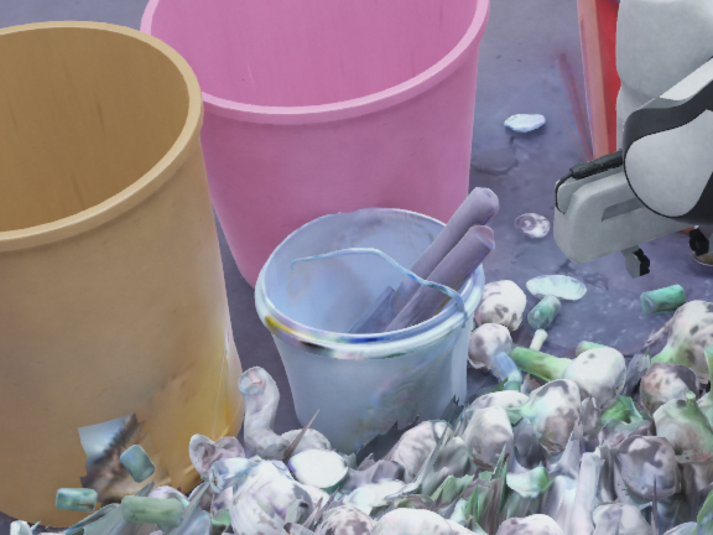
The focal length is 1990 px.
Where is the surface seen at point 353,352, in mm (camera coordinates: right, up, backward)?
(-2, -66, -1560)

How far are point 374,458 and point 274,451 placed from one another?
0.342 m

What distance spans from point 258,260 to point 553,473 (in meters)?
0.370

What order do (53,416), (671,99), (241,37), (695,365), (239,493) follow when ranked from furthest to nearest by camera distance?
(241,37) → (695,365) → (53,416) → (671,99) → (239,493)

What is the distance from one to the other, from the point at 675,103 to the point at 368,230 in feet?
1.206

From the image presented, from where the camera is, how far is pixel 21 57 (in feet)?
5.373

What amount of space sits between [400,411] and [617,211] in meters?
0.239

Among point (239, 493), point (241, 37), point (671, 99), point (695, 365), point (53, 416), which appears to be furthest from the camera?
point (241, 37)

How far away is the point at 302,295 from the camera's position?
170.6 centimetres

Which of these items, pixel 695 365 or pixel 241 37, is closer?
pixel 695 365

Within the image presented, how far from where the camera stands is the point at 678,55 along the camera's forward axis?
4.922 feet

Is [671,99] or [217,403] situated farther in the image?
[217,403]

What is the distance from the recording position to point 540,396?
1575 millimetres

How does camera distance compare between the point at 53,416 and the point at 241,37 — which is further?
the point at 241,37

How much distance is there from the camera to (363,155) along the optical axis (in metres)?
1.645

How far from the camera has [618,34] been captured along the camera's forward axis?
1.534m

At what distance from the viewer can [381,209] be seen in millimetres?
1688

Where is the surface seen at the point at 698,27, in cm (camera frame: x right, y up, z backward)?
(25.4, 17.8, -148.4)

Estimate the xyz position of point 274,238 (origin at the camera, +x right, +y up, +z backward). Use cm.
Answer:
(-7.2, 2.5, -173.3)

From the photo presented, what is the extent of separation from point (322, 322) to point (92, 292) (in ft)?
1.019

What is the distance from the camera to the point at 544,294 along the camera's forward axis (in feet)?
5.829

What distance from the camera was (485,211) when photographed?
1589mm

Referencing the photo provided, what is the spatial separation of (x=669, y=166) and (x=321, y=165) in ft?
1.105
